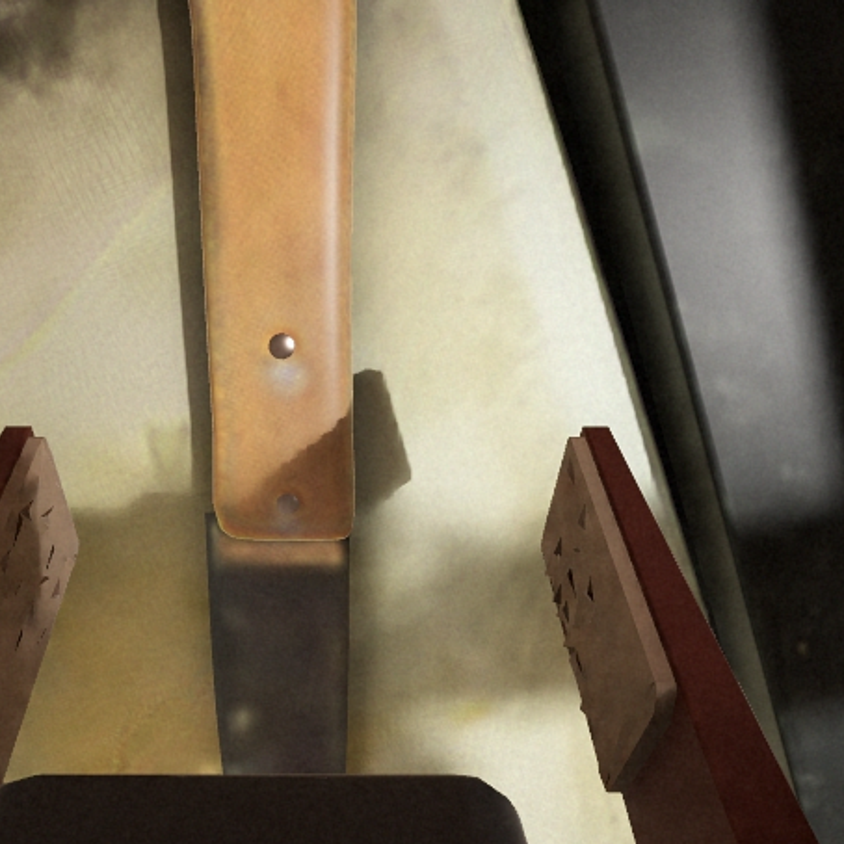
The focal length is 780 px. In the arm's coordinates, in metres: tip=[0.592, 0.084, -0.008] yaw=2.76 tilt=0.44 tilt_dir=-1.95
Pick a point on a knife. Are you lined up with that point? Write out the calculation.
Knife: pixel (285, 166)
Going straight down, the gripper lands at: (313, 439)
Error right in the image ~ -0.004 m
Error up in the image ~ 0.046 m
Image right, in the arm's axes = (cos(yaw), sin(yaw)) = (cos(2.76), sin(2.76)) = (-0.928, 0.372)
Image up, in the arm's axes = (-sin(yaw), cos(yaw)) = (-0.372, -0.928)
Move = error right * image right + error up * image up = -0.004 * (-0.928, 0.372) + 0.046 * (-0.372, -0.928) = (-0.013, -0.044) m
New position = tip + move = (0.592, 0.084) + (-0.013, -0.044) = (0.579, 0.040) m
Distance to move = sqrt((-0.013)**2 + (-0.044)**2) = 0.046 m
Lined up (within 0.02 m)? 0.046 >= 0.02, so no
